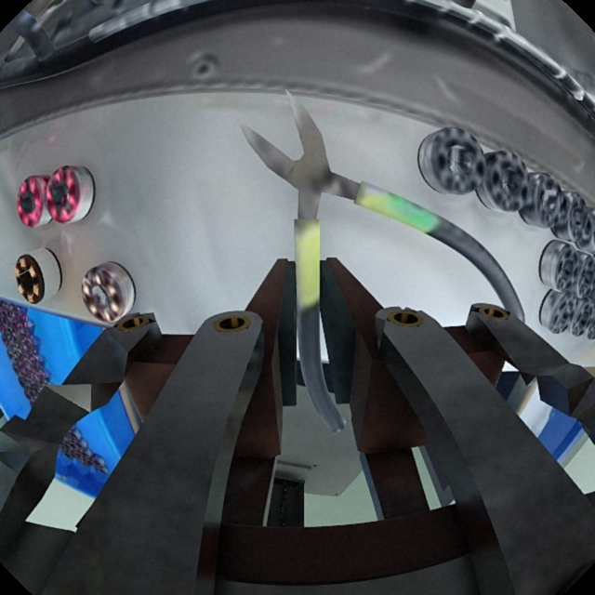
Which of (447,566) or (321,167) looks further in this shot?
(321,167)

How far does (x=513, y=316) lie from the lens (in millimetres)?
39

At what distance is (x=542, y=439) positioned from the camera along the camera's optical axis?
1.451ft

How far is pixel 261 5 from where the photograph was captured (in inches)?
2.97

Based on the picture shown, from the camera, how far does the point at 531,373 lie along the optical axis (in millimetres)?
27

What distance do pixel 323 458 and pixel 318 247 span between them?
921 mm

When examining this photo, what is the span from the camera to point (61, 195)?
0.116 m

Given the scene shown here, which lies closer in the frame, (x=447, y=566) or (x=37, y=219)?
(x=447, y=566)

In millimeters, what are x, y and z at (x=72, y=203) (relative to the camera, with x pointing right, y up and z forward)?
(-128, 54, 112)

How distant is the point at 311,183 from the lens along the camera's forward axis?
0.297ft

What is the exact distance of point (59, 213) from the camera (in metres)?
0.114

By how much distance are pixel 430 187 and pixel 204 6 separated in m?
0.148

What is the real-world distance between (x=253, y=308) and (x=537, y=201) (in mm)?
168

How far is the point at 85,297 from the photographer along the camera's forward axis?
0.436ft

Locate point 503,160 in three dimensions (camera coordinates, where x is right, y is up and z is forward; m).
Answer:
(0.108, 0.072, 0.103)

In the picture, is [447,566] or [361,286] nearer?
[447,566]

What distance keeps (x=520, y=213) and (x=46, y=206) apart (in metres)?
0.298
